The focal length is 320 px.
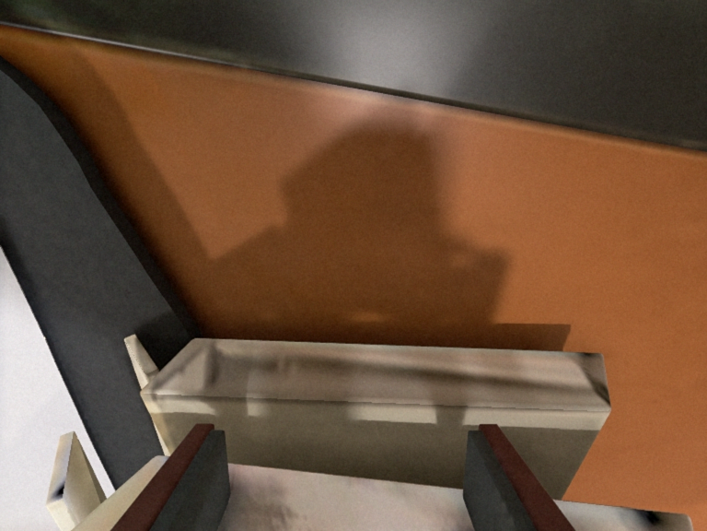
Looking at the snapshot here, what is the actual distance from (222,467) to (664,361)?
0.170 m

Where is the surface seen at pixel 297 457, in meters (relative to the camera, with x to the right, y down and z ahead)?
(-0.019, 0.065, 0.109)

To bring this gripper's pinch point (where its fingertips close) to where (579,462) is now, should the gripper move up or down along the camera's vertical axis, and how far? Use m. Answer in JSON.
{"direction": "down", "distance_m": 0.018}

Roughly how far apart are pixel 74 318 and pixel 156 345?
2.9 centimetres

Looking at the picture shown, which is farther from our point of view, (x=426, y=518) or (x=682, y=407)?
(x=682, y=407)

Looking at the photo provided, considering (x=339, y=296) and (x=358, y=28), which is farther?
(x=339, y=296)

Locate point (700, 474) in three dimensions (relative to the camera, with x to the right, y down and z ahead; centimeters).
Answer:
(18.6, 11.2, 17.3)

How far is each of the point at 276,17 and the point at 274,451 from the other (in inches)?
4.96

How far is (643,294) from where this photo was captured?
0.118m

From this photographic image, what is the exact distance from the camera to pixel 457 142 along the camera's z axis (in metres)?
0.093

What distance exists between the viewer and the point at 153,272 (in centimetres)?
10.6

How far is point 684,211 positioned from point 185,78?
0.155 metres

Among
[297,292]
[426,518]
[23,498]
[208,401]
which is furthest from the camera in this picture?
[23,498]

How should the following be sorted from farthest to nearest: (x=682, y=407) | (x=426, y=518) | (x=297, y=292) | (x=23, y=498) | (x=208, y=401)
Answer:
(x=23, y=498) → (x=682, y=407) → (x=297, y=292) → (x=208, y=401) → (x=426, y=518)

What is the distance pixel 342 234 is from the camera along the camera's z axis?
0.351ft

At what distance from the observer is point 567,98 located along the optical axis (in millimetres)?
87

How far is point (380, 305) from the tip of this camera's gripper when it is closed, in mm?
51

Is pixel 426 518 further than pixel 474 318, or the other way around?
pixel 474 318

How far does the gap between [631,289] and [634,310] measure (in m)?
0.011

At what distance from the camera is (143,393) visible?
0.097m

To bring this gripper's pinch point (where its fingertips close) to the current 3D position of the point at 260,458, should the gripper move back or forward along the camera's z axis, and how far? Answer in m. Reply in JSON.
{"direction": "forward", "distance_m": 0.027}

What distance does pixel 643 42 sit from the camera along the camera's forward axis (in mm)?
81

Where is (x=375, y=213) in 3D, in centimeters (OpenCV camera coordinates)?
(0.7, -1.7, 10.3)

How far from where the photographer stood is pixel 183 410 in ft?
0.327

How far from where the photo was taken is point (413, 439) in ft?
0.337

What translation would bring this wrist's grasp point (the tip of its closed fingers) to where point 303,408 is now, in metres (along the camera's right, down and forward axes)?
(-0.014, -0.003, 0.015)

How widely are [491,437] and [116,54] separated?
0.429ft
